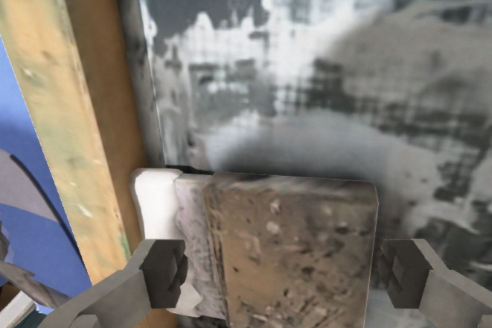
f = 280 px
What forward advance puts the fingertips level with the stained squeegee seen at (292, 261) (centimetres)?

1.3 centimetres or so.

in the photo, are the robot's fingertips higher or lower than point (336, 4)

In the photo, the robot's fingertips appear lower than point (336, 4).

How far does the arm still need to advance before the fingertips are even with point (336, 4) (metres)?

0.026 metres along the approach axis.

